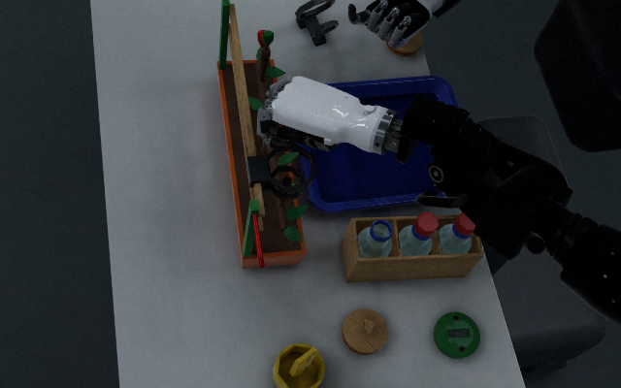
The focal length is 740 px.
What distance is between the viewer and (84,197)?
1.860m

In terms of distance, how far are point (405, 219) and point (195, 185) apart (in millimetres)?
316

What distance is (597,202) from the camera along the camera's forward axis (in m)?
2.073

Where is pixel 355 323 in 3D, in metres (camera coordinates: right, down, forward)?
(0.062, 0.178, 1.024)

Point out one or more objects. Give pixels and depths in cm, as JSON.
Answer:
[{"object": "round wooden lid", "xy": [361, 327], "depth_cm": 101.7}, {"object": "green lid", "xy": [454, 343], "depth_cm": 103.6}, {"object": "yellow octagonal container", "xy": [294, 366], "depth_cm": 93.3}]

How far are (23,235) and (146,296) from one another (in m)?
0.902

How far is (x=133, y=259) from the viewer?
1.043 meters

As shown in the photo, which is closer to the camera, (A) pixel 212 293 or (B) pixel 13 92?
(A) pixel 212 293

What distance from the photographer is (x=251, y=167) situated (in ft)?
3.031

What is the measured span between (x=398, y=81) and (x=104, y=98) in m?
0.469

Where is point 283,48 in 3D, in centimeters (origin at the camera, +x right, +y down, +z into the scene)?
(-4.5, -24.6, 125.1)

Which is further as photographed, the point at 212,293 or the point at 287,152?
the point at 287,152

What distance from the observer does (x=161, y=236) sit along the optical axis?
106.5 centimetres

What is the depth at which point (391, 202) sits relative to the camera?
3.640 feet

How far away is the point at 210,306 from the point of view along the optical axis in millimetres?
1028

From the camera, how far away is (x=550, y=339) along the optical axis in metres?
1.596

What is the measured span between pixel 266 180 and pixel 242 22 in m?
0.444

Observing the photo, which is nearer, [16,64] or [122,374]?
[122,374]
